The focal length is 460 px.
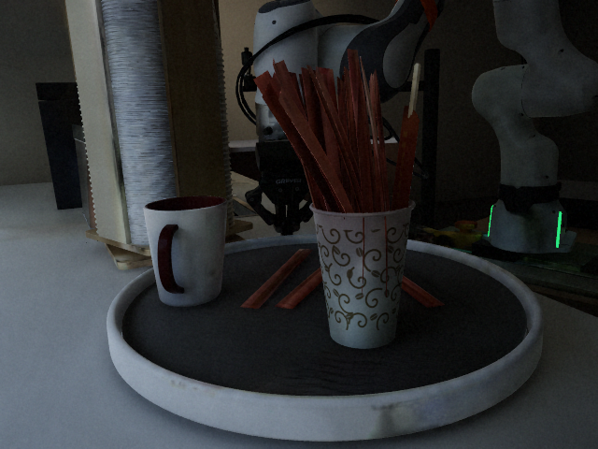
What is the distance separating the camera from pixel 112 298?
1.939 feet

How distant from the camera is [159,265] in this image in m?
0.45

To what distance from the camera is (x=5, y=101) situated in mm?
1722

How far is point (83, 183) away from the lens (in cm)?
104.8

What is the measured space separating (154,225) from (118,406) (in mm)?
179

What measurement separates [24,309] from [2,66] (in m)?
1.52

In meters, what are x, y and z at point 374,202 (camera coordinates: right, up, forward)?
(0.067, 0.020, 0.412)

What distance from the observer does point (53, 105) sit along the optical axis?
3.841ft

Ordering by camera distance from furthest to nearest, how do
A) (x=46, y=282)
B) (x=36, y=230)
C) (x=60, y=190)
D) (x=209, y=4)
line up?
(x=60, y=190) → (x=36, y=230) → (x=209, y=4) → (x=46, y=282)

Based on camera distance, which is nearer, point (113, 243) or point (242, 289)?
point (242, 289)

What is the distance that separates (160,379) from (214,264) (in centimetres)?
17.2

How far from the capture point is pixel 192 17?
0.69 metres

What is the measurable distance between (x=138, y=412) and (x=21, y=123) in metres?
1.76

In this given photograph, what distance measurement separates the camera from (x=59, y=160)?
1.20 metres

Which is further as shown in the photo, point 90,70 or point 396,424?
point 90,70

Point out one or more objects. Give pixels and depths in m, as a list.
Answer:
- white mug (172, 231): 0.454 m
- reddish-brown stick (262, 293): 0.518 m
- wooden cup holder (197, 143): 0.723 m
- white patterned paper cup (362, 316): 0.384 m

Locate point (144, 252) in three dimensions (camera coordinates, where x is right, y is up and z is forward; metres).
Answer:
(-0.232, -0.041, 0.693)

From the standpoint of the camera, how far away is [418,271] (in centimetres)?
58.2
